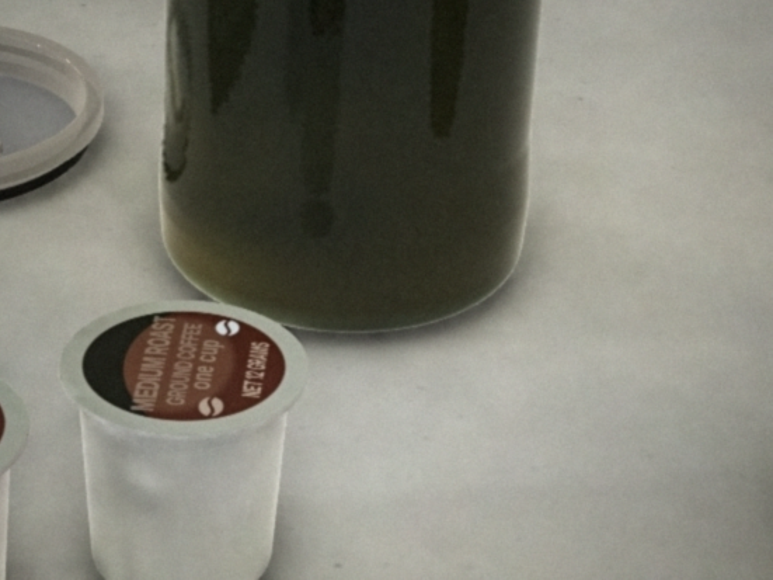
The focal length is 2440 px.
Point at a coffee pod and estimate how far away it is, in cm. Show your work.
Location: (220, 412)
Edges: (82, 440), (283, 440)
Size in pixels = 283 − 82 = 201 px
Real size ≈ 3.9 cm
Distance from the camera = focal length × real size / size in pixels = 2440 × 3.9 / 201 = 47.3 cm
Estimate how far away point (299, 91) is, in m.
0.548
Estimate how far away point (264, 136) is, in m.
0.557
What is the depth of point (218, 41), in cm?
55.3
